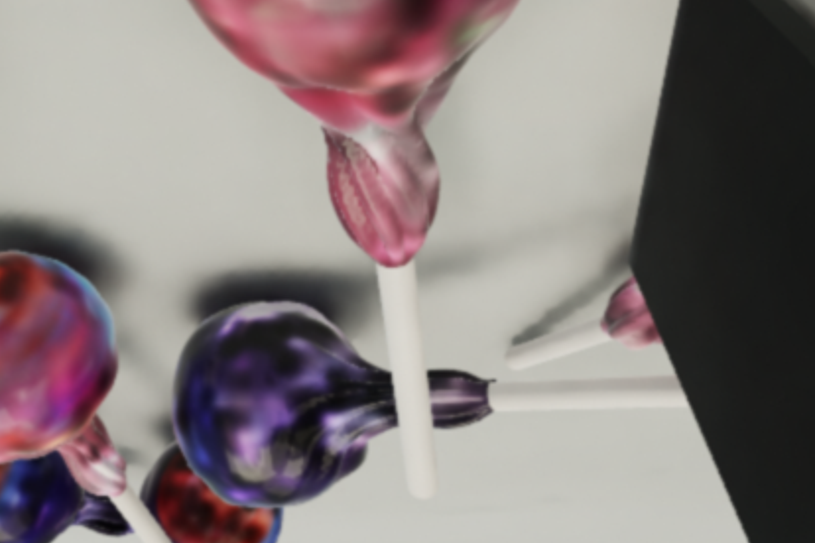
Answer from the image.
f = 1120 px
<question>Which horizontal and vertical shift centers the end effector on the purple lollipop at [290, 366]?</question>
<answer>left by 0.4 cm and down by 6.1 cm</answer>
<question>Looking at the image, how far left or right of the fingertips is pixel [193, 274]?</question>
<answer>left by 1.8 cm</answer>
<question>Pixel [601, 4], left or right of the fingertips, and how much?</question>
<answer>right by 2.7 cm</answer>
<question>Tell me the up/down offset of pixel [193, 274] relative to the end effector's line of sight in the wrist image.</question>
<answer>down by 5.6 cm</answer>
